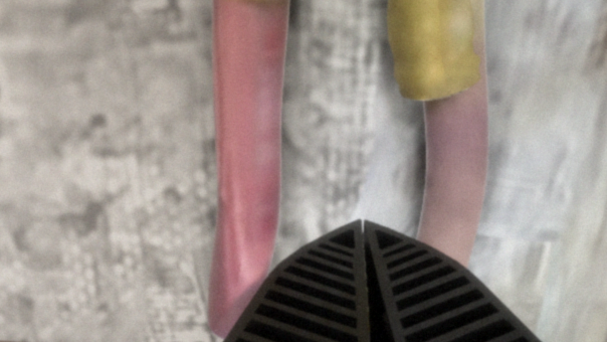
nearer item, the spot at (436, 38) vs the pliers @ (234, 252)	the spot at (436, 38)
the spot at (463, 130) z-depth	11.0 cm
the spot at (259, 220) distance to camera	11.8 cm
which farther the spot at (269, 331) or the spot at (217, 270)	the spot at (217, 270)
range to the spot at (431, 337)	7.8 cm
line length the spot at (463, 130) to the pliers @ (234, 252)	5.6 cm
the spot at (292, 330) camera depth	7.5 cm
